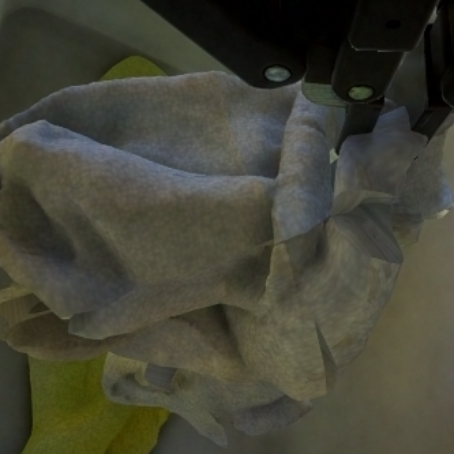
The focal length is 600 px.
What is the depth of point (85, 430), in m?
0.334
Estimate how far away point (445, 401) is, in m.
0.325
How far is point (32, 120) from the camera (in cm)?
17.5
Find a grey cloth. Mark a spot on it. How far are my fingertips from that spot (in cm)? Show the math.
Where the fingertips would meet: pixel (374, 128), depth ≈ 17.2 cm
Grey cloth: pixel (113, 228), depth ≈ 15.4 cm
Ahead = object depth - fingertip depth = 15.4 - 17.2 = -1.8 cm
Right of the fingertips ≈ -7.0 cm
Down from the fingertips ≈ 2.8 cm
Total distance = √(ahead² + right² + down²) = √((-1.8)² + (-7.0)² + 2.8²) = 7.8 cm
